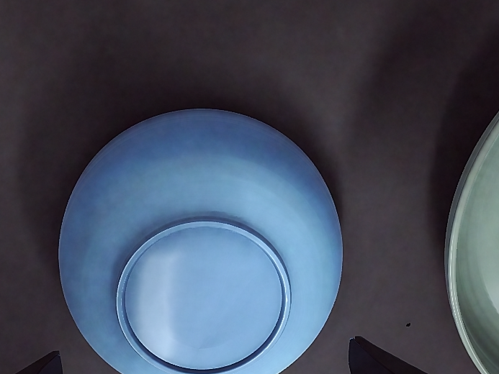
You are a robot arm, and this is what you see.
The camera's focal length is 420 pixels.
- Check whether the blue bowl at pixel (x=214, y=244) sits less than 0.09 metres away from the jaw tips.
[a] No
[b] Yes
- [b] Yes
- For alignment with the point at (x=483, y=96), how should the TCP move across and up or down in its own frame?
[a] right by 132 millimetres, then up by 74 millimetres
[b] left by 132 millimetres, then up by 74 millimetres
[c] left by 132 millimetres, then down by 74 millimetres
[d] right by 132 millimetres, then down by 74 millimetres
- [a] right by 132 millimetres, then up by 74 millimetres
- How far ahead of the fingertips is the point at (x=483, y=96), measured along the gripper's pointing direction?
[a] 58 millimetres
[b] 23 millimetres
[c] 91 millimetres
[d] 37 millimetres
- [c] 91 millimetres
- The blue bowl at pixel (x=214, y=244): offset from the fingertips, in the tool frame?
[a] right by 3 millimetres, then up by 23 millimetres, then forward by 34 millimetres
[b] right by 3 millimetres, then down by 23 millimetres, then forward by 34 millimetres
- [a] right by 3 millimetres, then up by 23 millimetres, then forward by 34 millimetres
